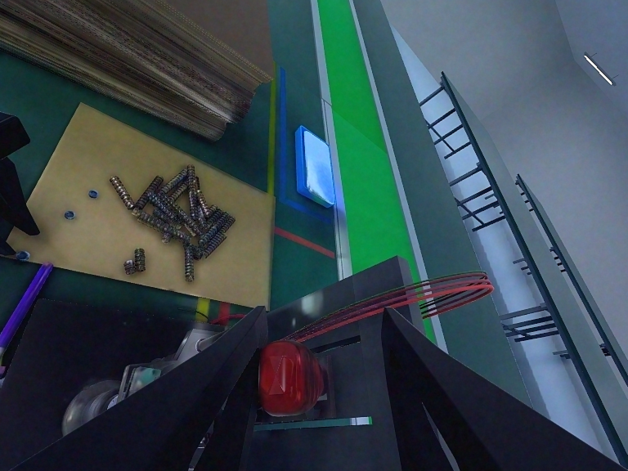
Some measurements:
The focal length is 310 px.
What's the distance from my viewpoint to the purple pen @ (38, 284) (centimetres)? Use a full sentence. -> From where the picture was taken, the purple pen @ (38, 284) is about 31.4 centimetres away.
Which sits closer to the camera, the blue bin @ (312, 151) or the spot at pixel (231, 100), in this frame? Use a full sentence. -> Depth-wise, of the blue bin @ (312, 151) and the spot at pixel (231, 100), the nearer is the spot at pixel (231, 100).
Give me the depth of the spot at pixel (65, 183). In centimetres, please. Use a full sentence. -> The distance from the camera to the spot at pixel (65, 183) is 38.1 centimetres.
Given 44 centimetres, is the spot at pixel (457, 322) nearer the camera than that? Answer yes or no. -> No.
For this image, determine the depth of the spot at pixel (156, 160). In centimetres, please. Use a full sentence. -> In this image, the depth of the spot at pixel (156, 160) is roughly 48.5 centimetres.
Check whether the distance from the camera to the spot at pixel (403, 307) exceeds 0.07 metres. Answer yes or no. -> Yes.
